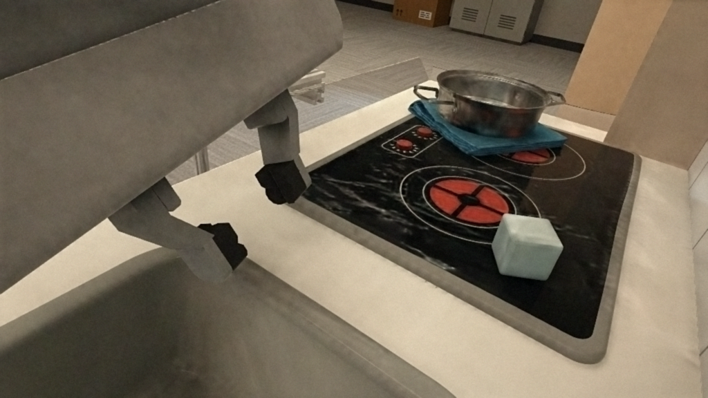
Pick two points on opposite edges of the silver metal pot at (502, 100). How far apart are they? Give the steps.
Real size: about 10.9 cm
Edges: (414, 85), (540, 117)
Size in pixels = sqrt((540 - 414)^2 + (117 - 85)^2) = 130 px
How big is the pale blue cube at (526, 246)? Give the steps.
Real size: about 3.5 cm
Edges: (492, 242), (561, 252)
Size in pixels = sqrt((561 - 492)^2 + (252 - 242)^2) = 70 px
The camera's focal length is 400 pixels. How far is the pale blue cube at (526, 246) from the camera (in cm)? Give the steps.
Depth = focal length * real size / size in pixels = 400 * 3.5 / 70 = 20.0 cm
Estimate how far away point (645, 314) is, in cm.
19.6
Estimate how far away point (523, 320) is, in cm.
17.8
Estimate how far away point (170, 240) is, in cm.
13.3
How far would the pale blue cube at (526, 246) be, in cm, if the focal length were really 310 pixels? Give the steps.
Depth = focal length * real size / size in pixels = 310 * 3.5 / 70 = 15.5 cm
